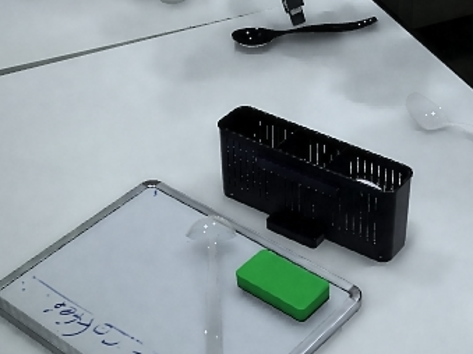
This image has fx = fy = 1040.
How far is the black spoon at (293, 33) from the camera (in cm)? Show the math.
Actual size ≈ 22.3 cm
Edge pixels: (233, 39), (365, 27)
Size in the image = √((365 - 233)² + (39 - 27)²) = 133 px
Distance from the camera = focal length · actual size / size in the image = 1040 · 22.3 / 133 = 174.4 cm
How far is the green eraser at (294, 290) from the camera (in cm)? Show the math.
Actual size ≈ 10.6 cm
Edge pixels: (245, 263), (321, 306)
Size in the image = √((321 - 245)² + (306 - 263)²) = 87 px
Distance from the camera = focal length · actual size / size in the image = 1040 · 10.6 / 87 = 126.7 cm
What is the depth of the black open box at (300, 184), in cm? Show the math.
Actual size ≈ 26.0 cm
Edge pixels: (220, 154), (407, 224)
Size in the image = √((407 - 220)² + (224 - 154)²) = 200 px
Distance from the camera = focal length · actual size / size in the image = 1040 · 26.0 / 200 = 135.2 cm
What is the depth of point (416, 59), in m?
1.665
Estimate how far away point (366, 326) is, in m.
1.191
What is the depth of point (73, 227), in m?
1.345
